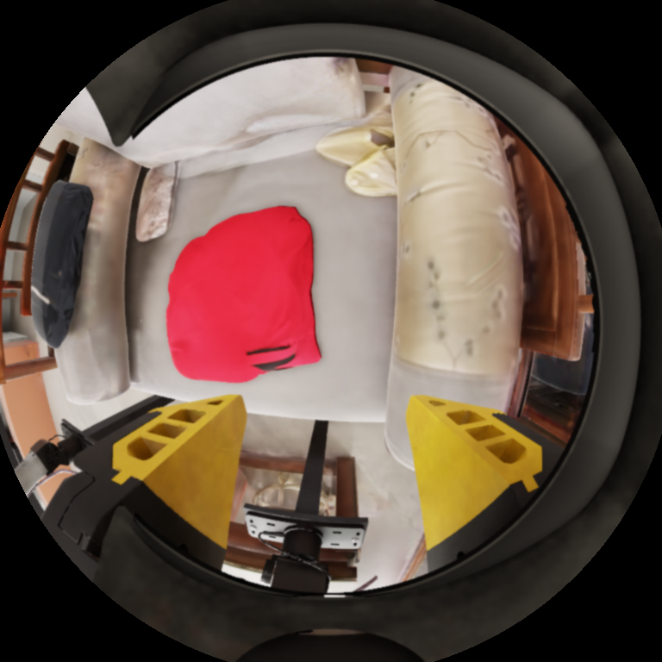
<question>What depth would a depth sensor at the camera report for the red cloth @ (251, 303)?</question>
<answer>approx. 29.9 cm</answer>
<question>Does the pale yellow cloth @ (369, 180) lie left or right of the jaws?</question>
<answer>right</answer>
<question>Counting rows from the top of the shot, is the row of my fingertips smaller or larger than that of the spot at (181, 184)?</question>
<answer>larger</answer>
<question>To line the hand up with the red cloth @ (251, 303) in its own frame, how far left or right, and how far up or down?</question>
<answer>left by 9.9 cm; down by 3.1 cm</answer>
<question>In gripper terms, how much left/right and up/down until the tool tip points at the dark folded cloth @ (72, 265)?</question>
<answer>left by 33.1 cm; up by 7.1 cm</answer>
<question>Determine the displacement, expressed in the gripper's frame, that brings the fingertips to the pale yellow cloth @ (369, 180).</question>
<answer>right by 6.1 cm; up by 13.3 cm; forward by 28.9 cm</answer>
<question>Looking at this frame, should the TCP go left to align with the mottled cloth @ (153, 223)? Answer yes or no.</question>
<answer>yes</answer>
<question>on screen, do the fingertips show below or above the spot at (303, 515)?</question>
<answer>above</answer>
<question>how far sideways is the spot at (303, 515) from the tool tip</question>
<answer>left by 4.1 cm</answer>
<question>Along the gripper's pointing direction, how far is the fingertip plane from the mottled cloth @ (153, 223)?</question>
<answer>approx. 28.8 cm</answer>
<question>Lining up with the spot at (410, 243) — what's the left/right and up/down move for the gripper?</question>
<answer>right by 8.5 cm; up by 5.1 cm</answer>
